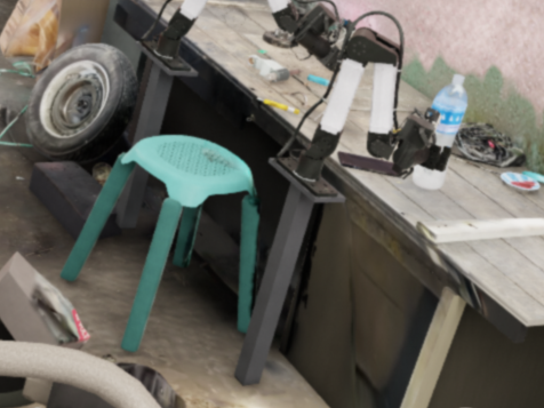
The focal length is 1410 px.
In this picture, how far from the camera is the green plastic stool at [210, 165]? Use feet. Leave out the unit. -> 12.7
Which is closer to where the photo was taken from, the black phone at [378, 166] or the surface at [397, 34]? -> black phone at [378, 166]
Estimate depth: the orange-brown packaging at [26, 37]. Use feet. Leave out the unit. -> 16.5
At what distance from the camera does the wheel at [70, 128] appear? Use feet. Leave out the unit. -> 15.3
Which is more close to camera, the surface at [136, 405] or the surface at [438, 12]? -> surface at [136, 405]
